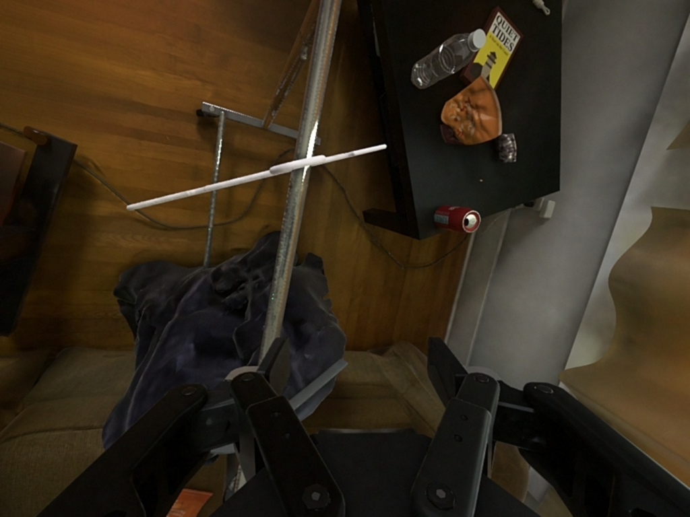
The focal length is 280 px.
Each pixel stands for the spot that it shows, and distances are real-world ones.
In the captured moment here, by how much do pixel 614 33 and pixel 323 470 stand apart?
57.86 inches

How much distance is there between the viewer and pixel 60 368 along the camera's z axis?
0.868m

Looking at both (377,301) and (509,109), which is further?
(377,301)

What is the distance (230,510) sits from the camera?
0.061 meters

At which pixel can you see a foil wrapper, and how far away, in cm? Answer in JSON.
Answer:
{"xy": [503, 152], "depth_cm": 79.5}

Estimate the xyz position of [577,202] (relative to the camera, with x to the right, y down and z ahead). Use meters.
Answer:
(0.817, -0.195, 0.990)

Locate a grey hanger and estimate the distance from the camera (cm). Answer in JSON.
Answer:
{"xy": [295, 400], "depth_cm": 48.0}

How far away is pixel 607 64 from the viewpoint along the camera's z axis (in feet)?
3.077

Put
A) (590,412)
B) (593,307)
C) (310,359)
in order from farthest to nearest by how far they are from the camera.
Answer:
1. (593,307)
2. (310,359)
3. (590,412)

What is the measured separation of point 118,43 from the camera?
0.834 m

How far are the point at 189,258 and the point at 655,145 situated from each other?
1.495 meters

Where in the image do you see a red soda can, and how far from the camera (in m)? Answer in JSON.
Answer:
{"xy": [455, 219], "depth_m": 0.720}

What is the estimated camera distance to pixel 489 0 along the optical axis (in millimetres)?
707

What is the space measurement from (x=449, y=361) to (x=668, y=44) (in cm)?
128.5

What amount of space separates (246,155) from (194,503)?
1.054 meters

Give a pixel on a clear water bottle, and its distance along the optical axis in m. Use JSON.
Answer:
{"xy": [439, 67], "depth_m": 0.593}

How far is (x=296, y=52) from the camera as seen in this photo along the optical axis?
1.201ft

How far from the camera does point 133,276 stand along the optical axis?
2.989 ft

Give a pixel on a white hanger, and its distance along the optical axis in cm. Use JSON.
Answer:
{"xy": [298, 164], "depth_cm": 25.0}

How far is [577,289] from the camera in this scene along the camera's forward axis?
96.9cm

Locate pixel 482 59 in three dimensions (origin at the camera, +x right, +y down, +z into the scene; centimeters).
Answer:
(35.1, -50.7, 71.8)

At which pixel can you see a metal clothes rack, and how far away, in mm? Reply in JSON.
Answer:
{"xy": [317, 24], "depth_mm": 241}

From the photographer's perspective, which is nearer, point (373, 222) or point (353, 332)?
point (373, 222)
